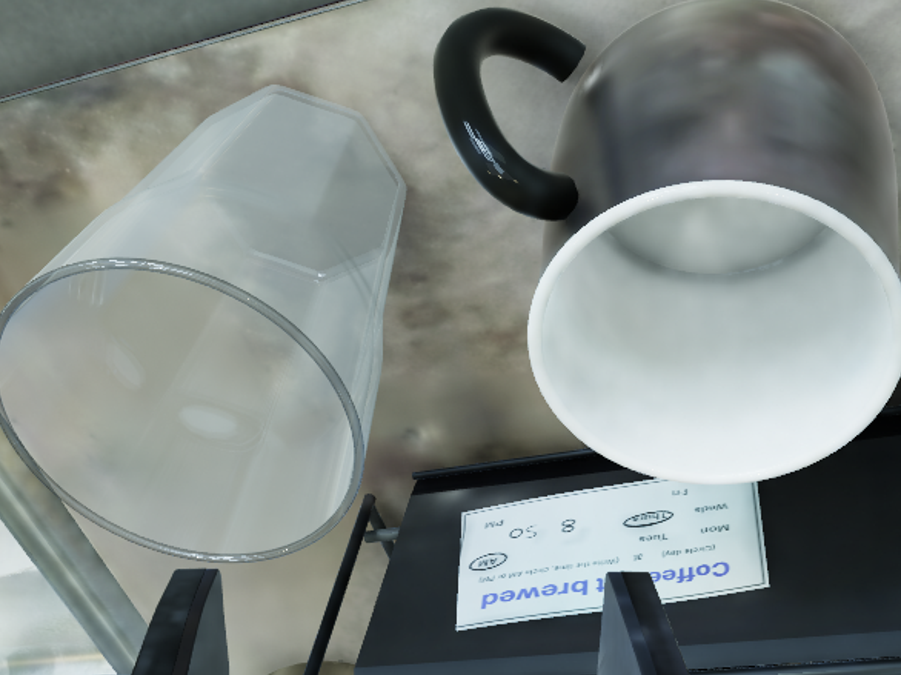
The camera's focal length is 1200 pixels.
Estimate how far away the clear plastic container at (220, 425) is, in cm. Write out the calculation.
Real size ≈ 13.0 cm
Opposite edges: (72, 508), (406, 189)
Size in the image = √((406 - 72)² + (508 - 189)²) = 462 px
Distance = focal length · real size / size in the image = 1200 · 13.0 / 462 = 33.8 cm
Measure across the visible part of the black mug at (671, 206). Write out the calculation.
Real size ≈ 11.8 cm
Opposite edges: (655, 12), (695, 484)
Size in the image = √((695 - 655)² + (484 - 12)²) = 474 px
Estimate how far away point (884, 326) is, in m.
0.263
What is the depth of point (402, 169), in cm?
36.0
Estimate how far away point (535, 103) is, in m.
0.338
